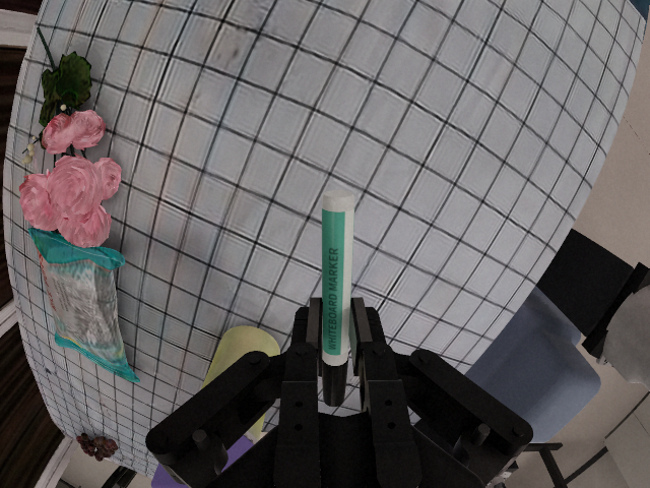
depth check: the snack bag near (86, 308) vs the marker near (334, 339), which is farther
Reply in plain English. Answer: That's the snack bag.
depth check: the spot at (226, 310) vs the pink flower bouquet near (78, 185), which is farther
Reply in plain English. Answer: That's the spot at (226, 310).
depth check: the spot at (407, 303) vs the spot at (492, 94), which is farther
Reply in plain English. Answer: That's the spot at (407, 303).
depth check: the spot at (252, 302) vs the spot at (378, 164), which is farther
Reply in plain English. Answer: That's the spot at (252, 302).
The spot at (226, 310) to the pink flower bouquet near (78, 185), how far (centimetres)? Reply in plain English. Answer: Roughly 21.2 cm in a straight line.
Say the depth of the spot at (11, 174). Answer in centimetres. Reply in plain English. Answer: It's about 27.3 cm away.
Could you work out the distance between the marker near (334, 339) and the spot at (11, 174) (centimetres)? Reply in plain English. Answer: Roughly 48.7 cm.
